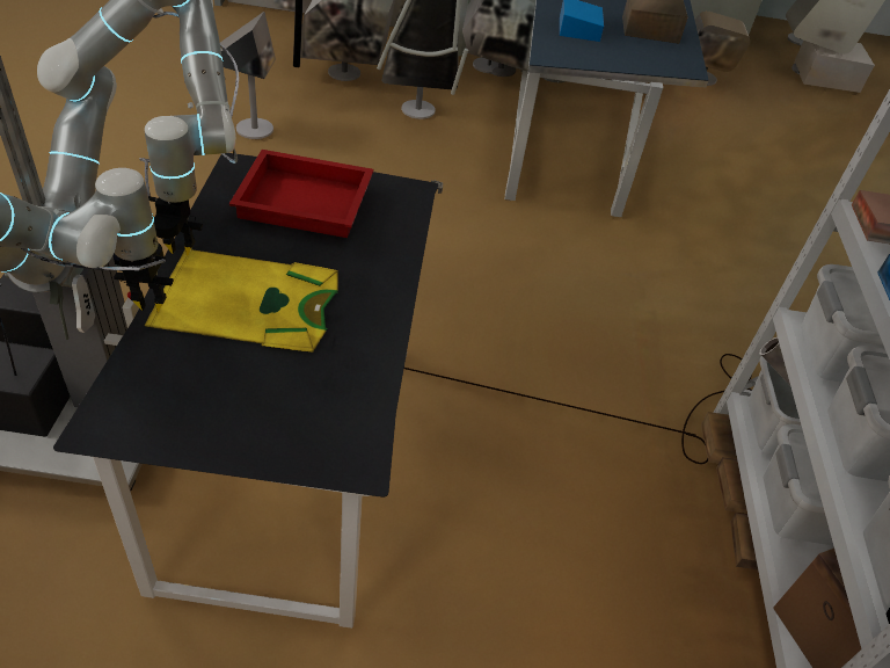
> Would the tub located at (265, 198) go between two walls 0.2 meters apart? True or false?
False.
